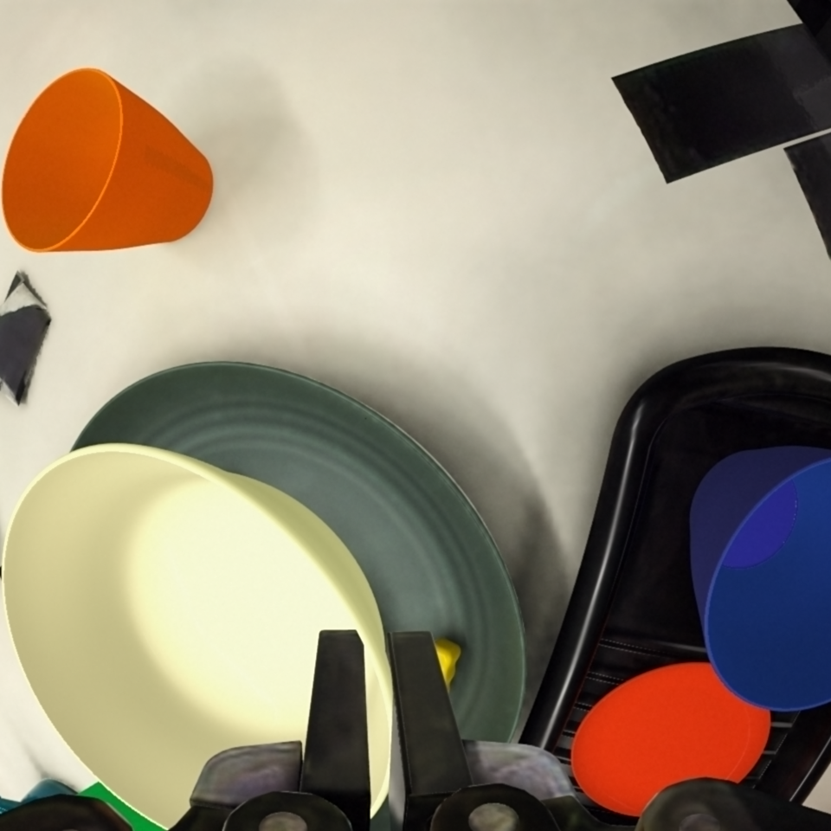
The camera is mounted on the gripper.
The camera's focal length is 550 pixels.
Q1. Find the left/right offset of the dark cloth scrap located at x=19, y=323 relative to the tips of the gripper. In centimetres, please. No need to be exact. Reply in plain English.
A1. The left/right gap between the gripper fingers and the dark cloth scrap located at x=19, y=323 measures 21 cm left.

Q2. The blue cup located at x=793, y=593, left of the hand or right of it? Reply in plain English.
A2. The lateral correction needed for the blue cup located at x=793, y=593 is to the right.

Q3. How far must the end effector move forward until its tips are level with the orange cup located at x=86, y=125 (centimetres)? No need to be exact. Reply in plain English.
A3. In the gripper's forward direction, the gap from the tips to the orange cup located at x=86, y=125 measures 15 cm.

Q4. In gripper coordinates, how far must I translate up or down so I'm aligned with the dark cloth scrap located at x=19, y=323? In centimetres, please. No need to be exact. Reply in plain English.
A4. In the end effector's frame, the vertical correction needed to align with the dark cloth scrap located at x=19, y=323 is 8 cm up.

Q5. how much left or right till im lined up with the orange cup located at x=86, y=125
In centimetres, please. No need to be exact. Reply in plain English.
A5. Measured sideways from the fingers, the position of the orange cup located at x=86, y=125 is 13 cm left.

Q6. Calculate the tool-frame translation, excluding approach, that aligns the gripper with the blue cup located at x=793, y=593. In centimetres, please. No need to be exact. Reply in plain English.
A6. Aligning the claw with the blue cup located at x=793, y=593 in the gripper frame takes 16 cm right and 3 cm down.

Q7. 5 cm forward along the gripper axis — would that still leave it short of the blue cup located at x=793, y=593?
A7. yes

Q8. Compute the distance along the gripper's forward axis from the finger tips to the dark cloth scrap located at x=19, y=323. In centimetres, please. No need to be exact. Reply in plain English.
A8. The gripper's remaining advance to be level with the dark cloth scrap located at x=19, y=323 is 23 cm.

